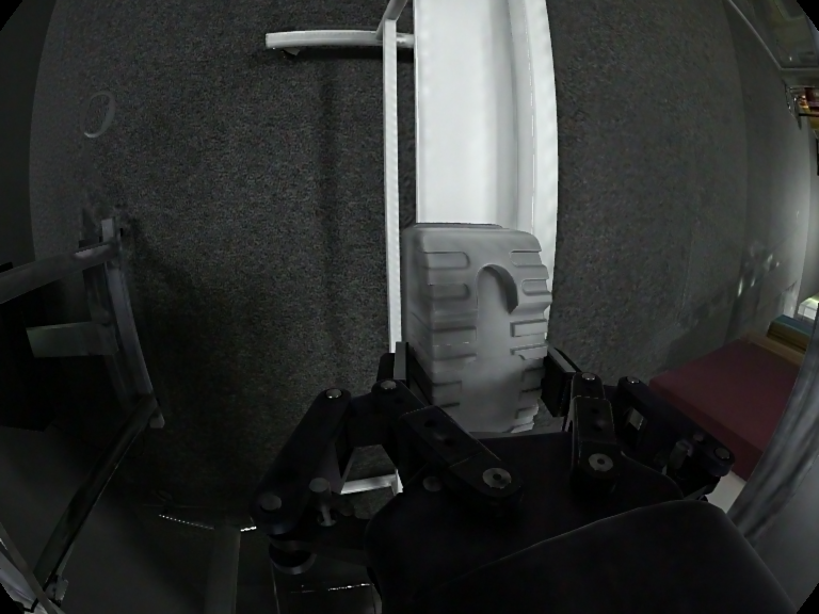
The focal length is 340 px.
* **the rolling whiteboard @ [502, 122] vertical displacement from fingertip boresight, wrist camera:** 136 mm up.
* **jaw tips to the rolling whiteboard @ [502, 122] forward along the gripper's pointing direction:** 88 mm.
* **required lateral move for the rolling whiteboard @ [502, 122]:** Right.
